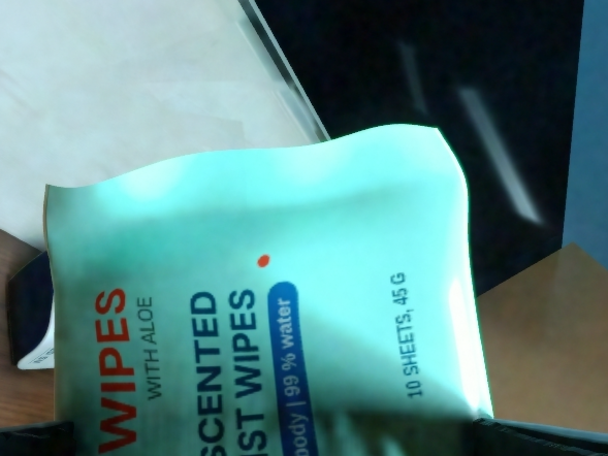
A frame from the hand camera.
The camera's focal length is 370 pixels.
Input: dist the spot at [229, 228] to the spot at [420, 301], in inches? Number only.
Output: 1.4
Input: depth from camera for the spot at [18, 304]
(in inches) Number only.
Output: 14.7
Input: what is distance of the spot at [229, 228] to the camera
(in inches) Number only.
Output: 2.6
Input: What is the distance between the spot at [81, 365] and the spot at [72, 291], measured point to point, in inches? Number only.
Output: 0.5
